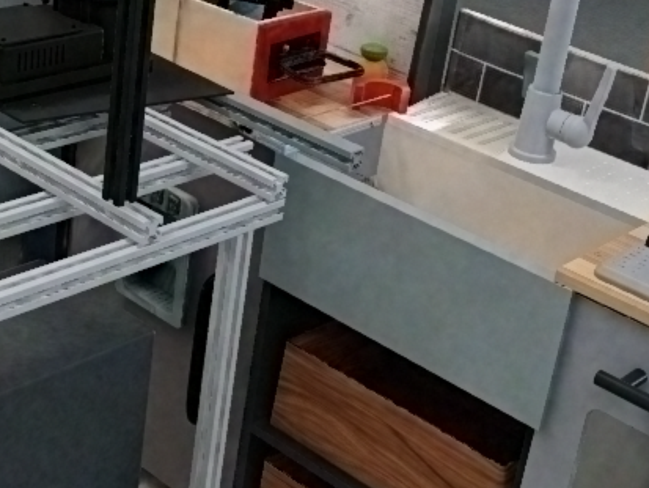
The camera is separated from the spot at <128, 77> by 0.99 m.
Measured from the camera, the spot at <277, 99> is 1.46 m away.
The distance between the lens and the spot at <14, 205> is 1.06 m.
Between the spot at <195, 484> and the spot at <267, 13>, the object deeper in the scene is the spot at <267, 13>.
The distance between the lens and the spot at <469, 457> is 1.34 m.
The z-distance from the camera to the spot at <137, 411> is 1.19 m.
